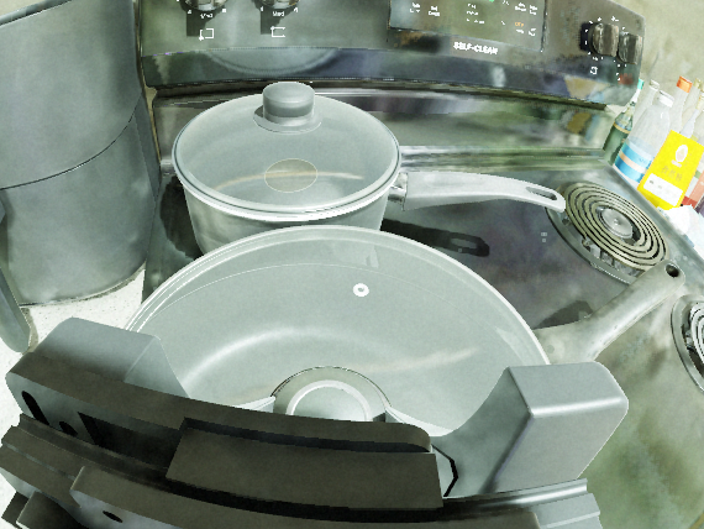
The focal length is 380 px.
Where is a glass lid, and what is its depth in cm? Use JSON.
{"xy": [326, 142], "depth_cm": 28.5}
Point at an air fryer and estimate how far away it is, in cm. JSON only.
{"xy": [27, 226], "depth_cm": 25.2}
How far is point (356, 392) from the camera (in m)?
0.139
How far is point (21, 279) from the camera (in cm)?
27.9
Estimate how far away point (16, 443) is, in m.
0.031
